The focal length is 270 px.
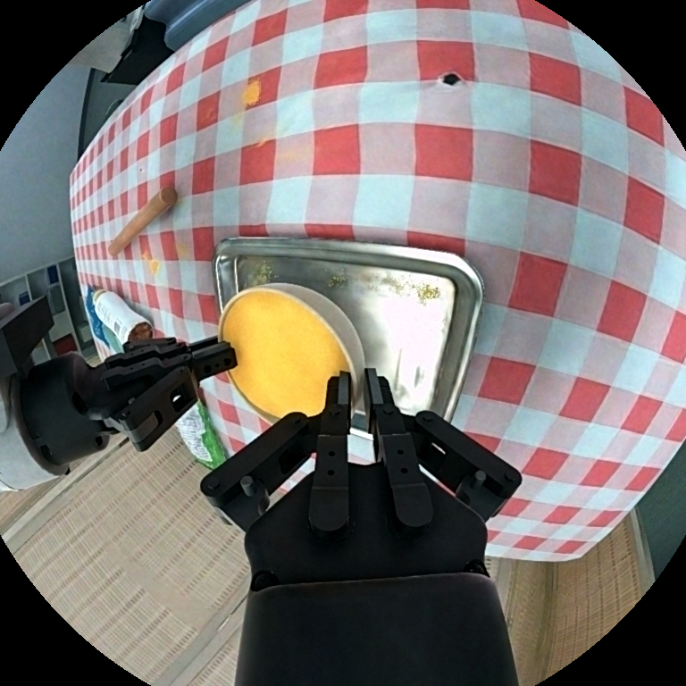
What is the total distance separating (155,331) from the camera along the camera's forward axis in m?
0.388

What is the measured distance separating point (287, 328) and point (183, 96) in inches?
12.95

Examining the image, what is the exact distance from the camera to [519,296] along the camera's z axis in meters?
0.157

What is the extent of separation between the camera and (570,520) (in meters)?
0.199

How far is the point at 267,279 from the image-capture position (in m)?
0.240

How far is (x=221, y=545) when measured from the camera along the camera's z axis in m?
0.432

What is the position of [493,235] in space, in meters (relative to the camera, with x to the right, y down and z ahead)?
(0.100, -0.071, 0.150)

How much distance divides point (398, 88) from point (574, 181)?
0.136 m

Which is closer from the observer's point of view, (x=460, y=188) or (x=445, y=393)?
(x=460, y=188)

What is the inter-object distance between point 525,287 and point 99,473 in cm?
83.6

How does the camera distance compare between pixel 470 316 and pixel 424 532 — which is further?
pixel 470 316

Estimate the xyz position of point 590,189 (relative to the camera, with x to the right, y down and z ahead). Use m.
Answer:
(0.163, -0.101, 0.104)

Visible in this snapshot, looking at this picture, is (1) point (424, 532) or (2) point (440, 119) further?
(2) point (440, 119)

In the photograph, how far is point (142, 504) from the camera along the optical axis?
418 millimetres

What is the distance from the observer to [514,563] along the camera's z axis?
32.6 cm

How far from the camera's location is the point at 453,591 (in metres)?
0.036

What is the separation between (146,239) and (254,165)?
0.235 m

